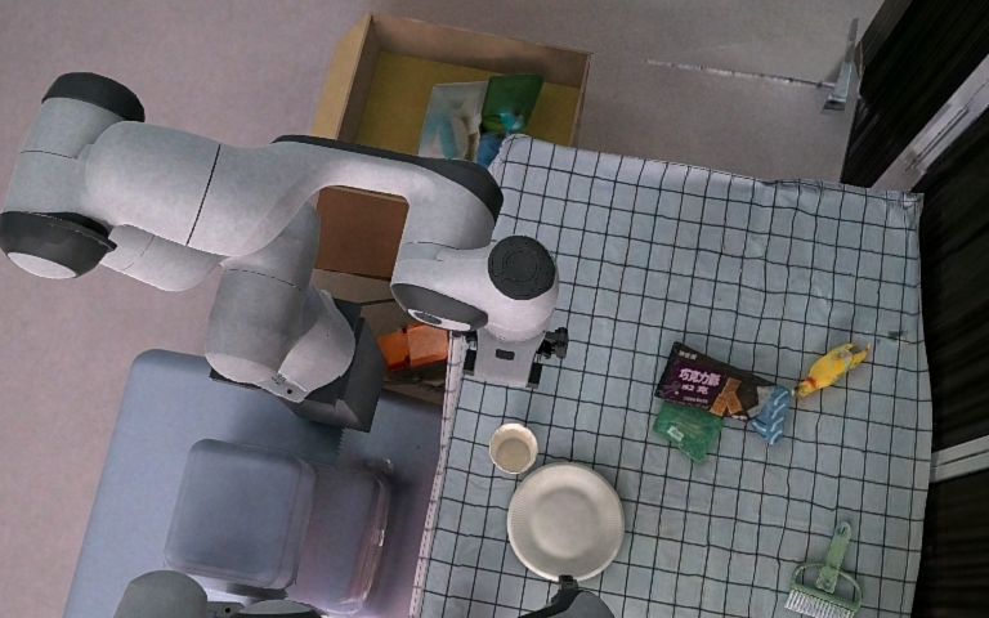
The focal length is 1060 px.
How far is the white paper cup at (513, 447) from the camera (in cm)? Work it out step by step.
True size ≈ 7.3 cm
Opposite edges: (492, 437), (535, 458)
Size in the image = √((535 - 492)² + (458 - 437)²) = 48 px
Depth = focal length × true size / size in the image = 1060 × 7.3 / 48 = 161.2 cm
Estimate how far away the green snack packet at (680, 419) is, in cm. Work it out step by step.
True size ≈ 9.6 cm
Opposite edges: (662, 406), (713, 443)
Size in the image = √((713 - 662)² + (443 - 406)²) = 63 px
Depth = focal length × true size / size in the image = 1060 × 9.6 / 63 = 161.5 cm
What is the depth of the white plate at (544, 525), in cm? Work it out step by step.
True size ≈ 17.9 cm
Opposite edges: (507, 521), (624, 521)
Size in the image = 624 - 507 = 117 px
Depth = focal length × true size / size in the image = 1060 × 17.9 / 117 = 162.2 cm
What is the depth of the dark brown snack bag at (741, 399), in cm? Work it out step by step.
True size ≈ 19.9 cm
Opposite edges: (664, 368), (785, 417)
Size in the image = √((785 - 664)² + (417 - 368)²) = 131 px
Depth = focal length × true size / size in the image = 1060 × 19.9 / 131 = 161.0 cm
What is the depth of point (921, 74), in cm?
205.7
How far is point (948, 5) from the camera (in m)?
1.986
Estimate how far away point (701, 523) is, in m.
1.638
